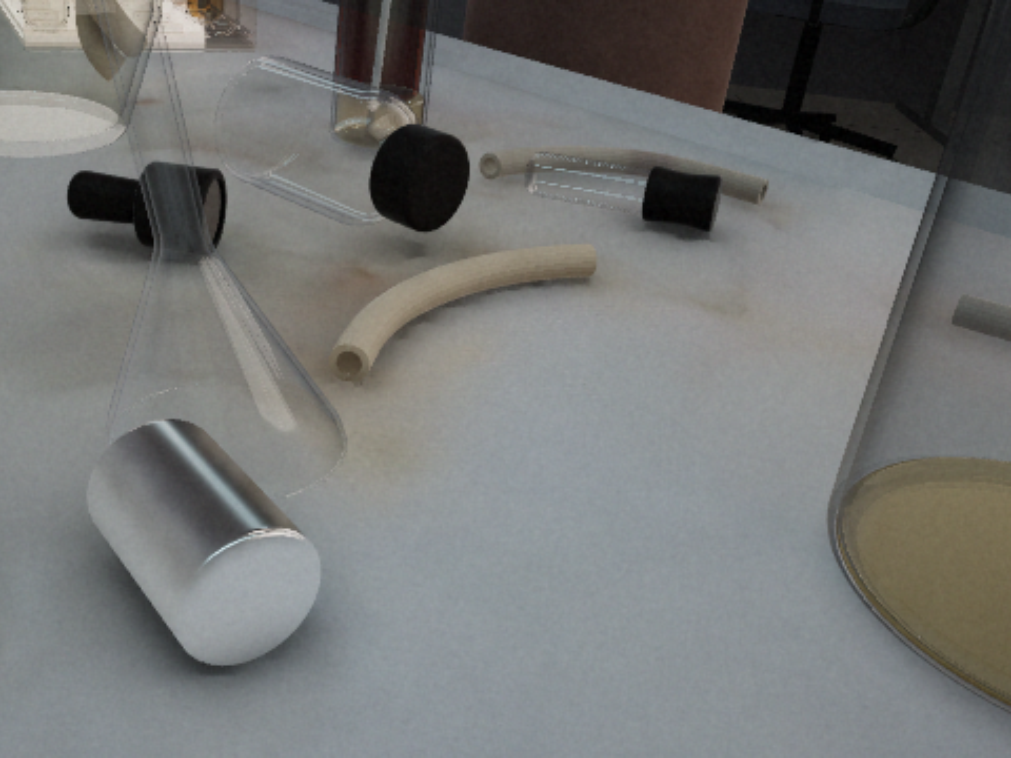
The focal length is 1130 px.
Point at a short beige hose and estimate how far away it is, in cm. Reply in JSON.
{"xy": [346, 367], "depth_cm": 20.7}
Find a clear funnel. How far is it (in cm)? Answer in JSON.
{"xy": [226, 354], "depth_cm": 15.8}
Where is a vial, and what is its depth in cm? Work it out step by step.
Position in the image: (552, 180)
Opposite edges: (526, 172), (644, 191)
Size in the image = √((644 − 526)² + (191 − 172)²) = 120 px
Actual size ≈ 3.2 cm
Depth = focal length × actual size ÷ size in the image = 1130 × 3.2 ÷ 120 = 30.1 cm
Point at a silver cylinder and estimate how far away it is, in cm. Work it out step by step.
Position in the image: (262, 592)
Opposite edges: (109, 446), (287, 637)
Size in the image = √((287 − 109)² + (637 − 446)²) = 261 px
Actual size ≈ 3.3 cm
Depth = focal length × actual size ÷ size in the image = 1130 × 3.3 ÷ 261 = 14.3 cm
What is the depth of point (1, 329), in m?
0.210
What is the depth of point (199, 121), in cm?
34.8
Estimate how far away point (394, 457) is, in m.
0.183
